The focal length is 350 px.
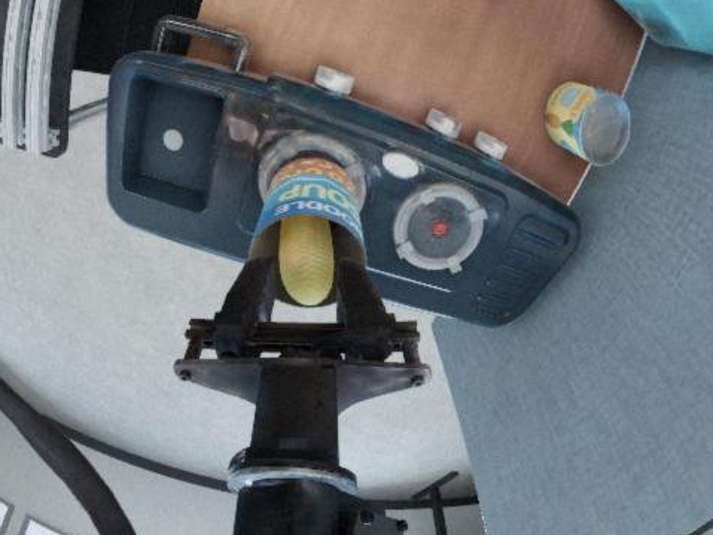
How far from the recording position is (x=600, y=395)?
0.243 metres

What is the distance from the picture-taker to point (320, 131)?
22.2 centimetres

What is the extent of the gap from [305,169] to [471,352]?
1.141ft

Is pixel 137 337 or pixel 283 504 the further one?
pixel 137 337

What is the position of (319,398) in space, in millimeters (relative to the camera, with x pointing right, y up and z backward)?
(-12, -43, -110)

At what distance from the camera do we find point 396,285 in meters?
0.318

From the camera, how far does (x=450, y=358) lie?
19.12 inches

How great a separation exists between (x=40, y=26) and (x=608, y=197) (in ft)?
1.863

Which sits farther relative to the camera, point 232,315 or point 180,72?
point 180,72

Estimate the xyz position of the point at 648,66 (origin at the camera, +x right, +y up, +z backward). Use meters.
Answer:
(0.308, 0.190, -0.228)

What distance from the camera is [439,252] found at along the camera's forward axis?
291mm

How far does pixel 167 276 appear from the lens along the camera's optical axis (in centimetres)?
113.9

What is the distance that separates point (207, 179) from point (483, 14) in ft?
0.858

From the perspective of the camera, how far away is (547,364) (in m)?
0.317

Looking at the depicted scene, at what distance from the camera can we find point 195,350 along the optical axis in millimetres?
129

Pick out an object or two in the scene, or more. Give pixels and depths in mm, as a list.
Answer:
- dark blue toy stove [243,130]: 219 mm
- pale yellow corn [317,254]: 191 mm

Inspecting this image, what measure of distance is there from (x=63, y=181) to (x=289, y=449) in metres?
1.306

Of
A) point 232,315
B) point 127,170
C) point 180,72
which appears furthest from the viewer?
point 127,170
